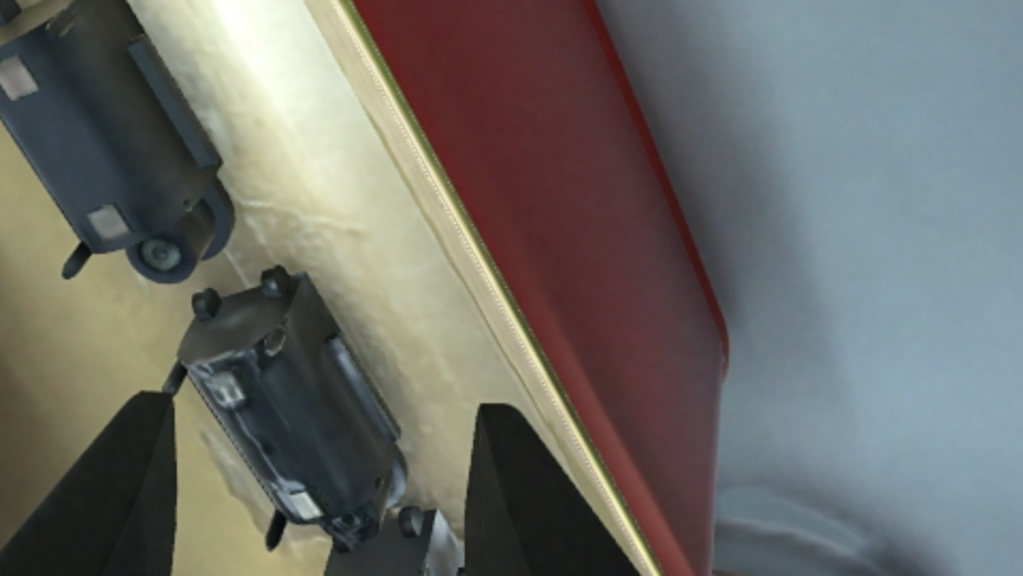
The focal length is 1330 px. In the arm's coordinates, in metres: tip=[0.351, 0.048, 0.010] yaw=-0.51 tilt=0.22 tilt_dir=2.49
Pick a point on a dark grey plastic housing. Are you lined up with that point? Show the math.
Dark grey plastic housing: pixel (278, 336)
Going straight down, the gripper lands at: (416, 186)
Gap right in the picture: about -0.012 m
Gap up in the picture: about -0.015 m
Picture right, in the arm's axes = (cos(yaw), sin(yaw)) = (cos(-0.51), sin(-0.51)) = (0.873, -0.488)
Picture up, in the arm's axes = (-sin(yaw), cos(yaw)) = (0.488, 0.873)
Move = gap right * picture right + gap up * picture up = -0.012 * (0.873, -0.488) + (-0.015) * (0.488, 0.873) = (-0.018, -0.007) m
Goal = tip + move = (0.351, 0.048) + (-0.018, -0.007) = (0.333, 0.041) m
Length of the move = sqrt((-0.018)^2 + (-0.007)^2) = 0.019 m
Lined up (within 0.02 m)? 0.019 < 0.02, so yes
